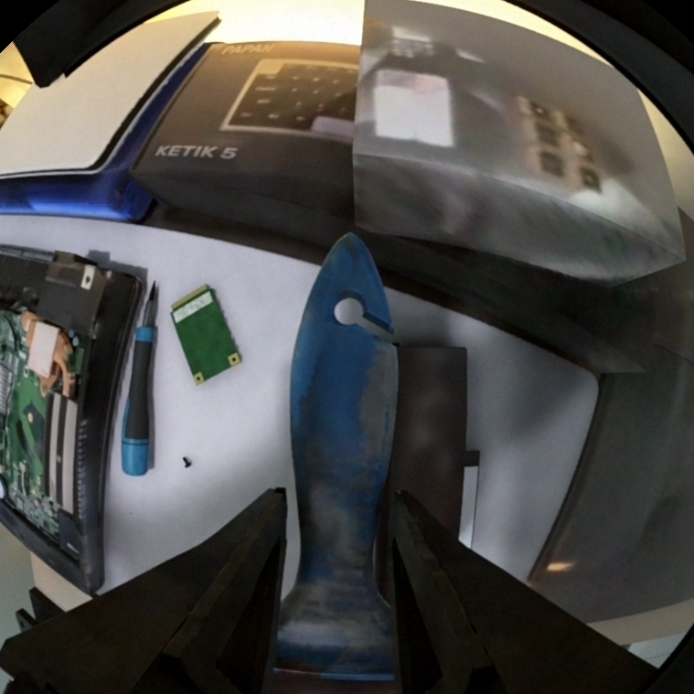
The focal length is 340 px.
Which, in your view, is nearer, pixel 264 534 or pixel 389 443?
pixel 264 534

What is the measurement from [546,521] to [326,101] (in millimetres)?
273

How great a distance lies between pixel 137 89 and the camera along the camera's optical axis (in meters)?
0.14

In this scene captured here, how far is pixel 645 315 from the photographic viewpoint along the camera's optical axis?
0.427 ft

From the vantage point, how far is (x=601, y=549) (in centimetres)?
15.2

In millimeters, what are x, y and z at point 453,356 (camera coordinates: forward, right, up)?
(155, 51, -4)

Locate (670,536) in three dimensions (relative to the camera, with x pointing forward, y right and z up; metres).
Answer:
(0.148, 0.267, -0.142)

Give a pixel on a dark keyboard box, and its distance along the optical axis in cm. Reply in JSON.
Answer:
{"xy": [294, 107], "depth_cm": 14.8}

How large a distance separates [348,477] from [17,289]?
0.31 metres

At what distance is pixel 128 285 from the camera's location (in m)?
0.17

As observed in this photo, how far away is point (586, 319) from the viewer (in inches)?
5.17

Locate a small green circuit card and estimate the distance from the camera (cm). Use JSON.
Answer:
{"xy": [200, 323], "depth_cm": 17.7}

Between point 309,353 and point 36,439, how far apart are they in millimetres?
238

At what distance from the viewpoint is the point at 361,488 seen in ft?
0.26

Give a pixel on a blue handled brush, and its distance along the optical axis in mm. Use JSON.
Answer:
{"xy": [340, 371], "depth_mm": 84}

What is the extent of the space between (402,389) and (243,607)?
122 millimetres

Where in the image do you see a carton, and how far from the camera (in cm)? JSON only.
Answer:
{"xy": [433, 111], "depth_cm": 8.5}

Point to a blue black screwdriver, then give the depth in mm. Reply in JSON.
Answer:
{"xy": [132, 457], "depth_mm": 158}

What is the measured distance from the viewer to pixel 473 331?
0.17m

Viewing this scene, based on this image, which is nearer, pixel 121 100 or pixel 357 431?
pixel 357 431

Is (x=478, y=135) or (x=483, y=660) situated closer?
(x=483, y=660)

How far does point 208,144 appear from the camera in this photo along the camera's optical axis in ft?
0.48
